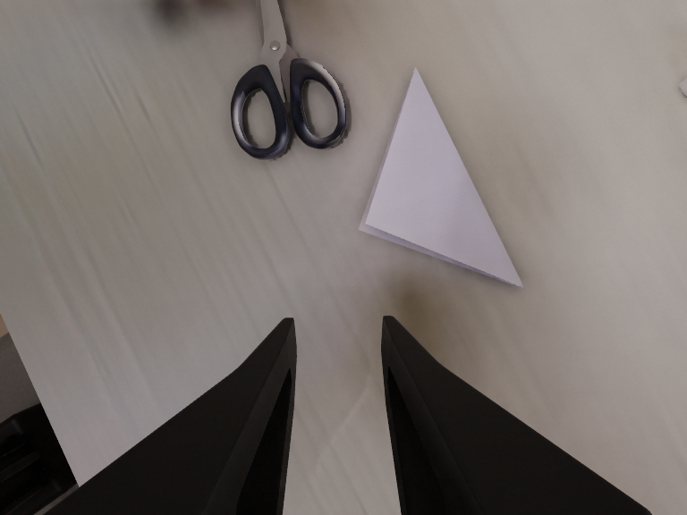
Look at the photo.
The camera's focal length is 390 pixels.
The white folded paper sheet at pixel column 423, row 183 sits 211 mm from the camera.
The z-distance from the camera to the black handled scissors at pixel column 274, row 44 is 214 mm.
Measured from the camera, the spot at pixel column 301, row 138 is 212 mm away.
